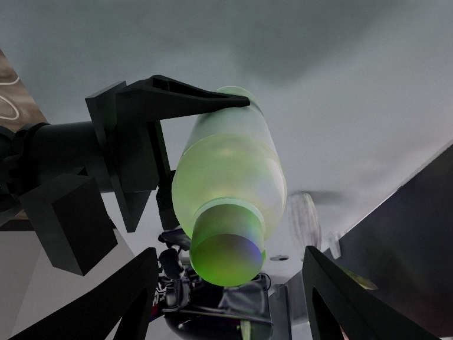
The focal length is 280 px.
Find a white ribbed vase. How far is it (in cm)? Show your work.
Pixel: (307, 214)
Edges: (288, 229), (319, 222)
Apparent size = √((319 − 288)² + (229 − 222)²) = 32 px
Real size ≈ 6.1 cm
Distance = focal length × real size ÷ apparent size = 280 × 6.1 ÷ 32 = 53.4 cm
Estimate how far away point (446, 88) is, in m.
0.35
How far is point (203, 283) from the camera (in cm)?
107.9
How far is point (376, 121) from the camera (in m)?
0.40
